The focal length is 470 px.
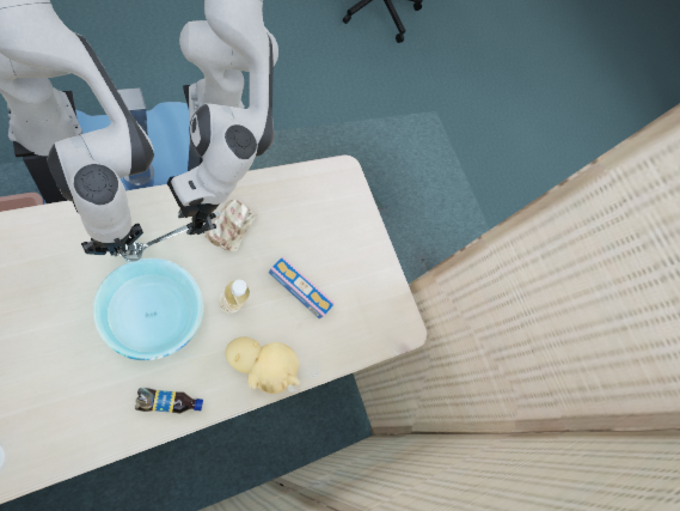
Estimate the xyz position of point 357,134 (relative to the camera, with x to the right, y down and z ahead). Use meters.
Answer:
(0.102, -0.688, 2.662)

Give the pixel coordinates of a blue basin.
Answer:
(126, 316)

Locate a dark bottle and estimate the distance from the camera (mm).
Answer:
[144, 400], 1143 mm

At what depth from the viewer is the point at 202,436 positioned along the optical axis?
74.29 inches

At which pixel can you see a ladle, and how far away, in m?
(130, 251), 1.130 m

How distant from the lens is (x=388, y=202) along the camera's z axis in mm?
2573

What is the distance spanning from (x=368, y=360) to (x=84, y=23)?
2234 millimetres

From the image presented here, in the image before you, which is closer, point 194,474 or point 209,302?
point 209,302

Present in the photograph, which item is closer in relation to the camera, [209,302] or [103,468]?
[209,302]

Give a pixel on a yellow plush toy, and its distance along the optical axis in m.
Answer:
[268, 363], 1.219 m

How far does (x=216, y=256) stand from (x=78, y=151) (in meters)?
0.61

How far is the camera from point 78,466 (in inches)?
43.35

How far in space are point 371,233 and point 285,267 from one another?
1.138 feet

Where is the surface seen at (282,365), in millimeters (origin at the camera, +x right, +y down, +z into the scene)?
(-150, 287, 1227)

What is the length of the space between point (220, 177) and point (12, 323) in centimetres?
69.4

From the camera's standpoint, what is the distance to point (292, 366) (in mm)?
1253

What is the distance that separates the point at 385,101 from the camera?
2.82 m

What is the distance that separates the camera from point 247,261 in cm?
140.8

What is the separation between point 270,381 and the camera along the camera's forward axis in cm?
121.4

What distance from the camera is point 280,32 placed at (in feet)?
8.96

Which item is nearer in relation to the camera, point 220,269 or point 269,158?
point 220,269
